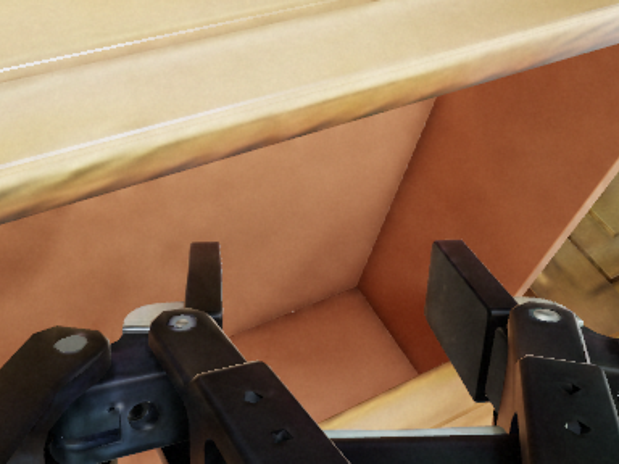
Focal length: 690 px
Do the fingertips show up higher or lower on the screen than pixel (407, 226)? lower
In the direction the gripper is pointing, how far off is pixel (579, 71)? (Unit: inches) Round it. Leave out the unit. 8
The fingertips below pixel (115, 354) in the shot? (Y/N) N
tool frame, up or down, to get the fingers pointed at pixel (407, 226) down
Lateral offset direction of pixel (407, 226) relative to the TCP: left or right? right
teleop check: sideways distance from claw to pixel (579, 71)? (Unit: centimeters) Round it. right 17
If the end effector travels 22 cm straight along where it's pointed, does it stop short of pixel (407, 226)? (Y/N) Y
